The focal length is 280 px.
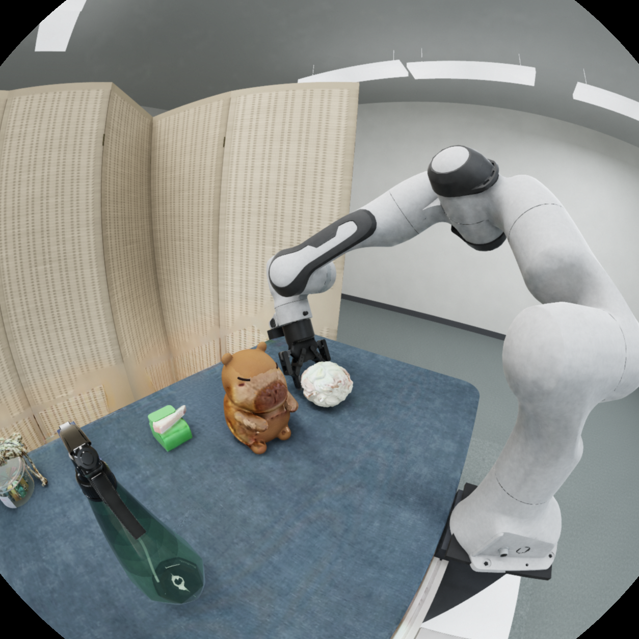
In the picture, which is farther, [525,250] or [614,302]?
[525,250]

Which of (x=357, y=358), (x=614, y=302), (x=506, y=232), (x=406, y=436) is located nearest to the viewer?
(x=614, y=302)

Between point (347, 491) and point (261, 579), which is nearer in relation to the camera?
point (261, 579)

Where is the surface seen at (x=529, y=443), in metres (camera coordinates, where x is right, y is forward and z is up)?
(0.241, 0.238, -0.142)

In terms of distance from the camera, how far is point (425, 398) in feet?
2.321

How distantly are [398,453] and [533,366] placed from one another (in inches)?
15.82

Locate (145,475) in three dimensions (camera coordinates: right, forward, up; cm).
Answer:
(-31.7, 38.9, -28.4)

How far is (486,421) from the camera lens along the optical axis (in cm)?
166.8

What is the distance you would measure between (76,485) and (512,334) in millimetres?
697

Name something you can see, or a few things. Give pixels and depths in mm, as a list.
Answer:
- brown capybara toy [257,413]: 482 mm
- white ruffled ball [334,381]: 620 mm
- green block [167,440]: 454 mm

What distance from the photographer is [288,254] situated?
0.558 meters

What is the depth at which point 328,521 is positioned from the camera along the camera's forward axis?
36.7 cm

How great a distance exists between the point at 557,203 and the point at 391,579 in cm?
56.6

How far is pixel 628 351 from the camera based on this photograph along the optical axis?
0.160 metres

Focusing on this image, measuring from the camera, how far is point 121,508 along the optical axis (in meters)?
0.113

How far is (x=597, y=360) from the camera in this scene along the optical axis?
0.160 meters

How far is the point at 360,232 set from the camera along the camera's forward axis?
498mm

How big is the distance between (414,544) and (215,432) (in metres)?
0.437
